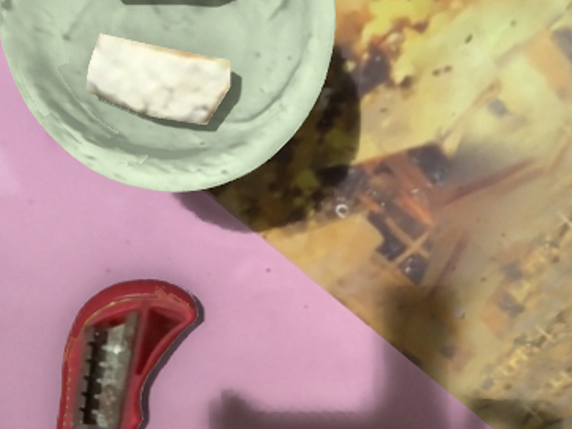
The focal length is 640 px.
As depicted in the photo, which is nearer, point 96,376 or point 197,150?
point 197,150

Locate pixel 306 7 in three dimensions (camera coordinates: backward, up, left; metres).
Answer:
(-0.155, 0.048, -0.004)

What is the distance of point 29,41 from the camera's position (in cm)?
15.0

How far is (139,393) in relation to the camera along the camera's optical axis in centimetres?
27.5

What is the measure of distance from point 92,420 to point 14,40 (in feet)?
0.611

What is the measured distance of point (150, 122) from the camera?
0.166 meters

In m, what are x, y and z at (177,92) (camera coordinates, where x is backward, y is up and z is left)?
(-0.154, 0.029, 0.026)

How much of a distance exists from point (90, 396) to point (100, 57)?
0.570ft

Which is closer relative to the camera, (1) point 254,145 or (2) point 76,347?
(1) point 254,145

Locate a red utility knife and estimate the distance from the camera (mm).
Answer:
(95, 391), 270 mm

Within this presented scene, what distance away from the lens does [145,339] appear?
262 millimetres

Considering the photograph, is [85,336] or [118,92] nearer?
[118,92]

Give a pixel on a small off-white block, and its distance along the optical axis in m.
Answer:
(164, 68), 0.150 m

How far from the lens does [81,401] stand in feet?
0.892

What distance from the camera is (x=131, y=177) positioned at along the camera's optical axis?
162 mm

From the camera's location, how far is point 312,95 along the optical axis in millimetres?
160

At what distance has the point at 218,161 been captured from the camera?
166 mm

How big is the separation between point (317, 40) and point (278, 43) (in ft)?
0.037
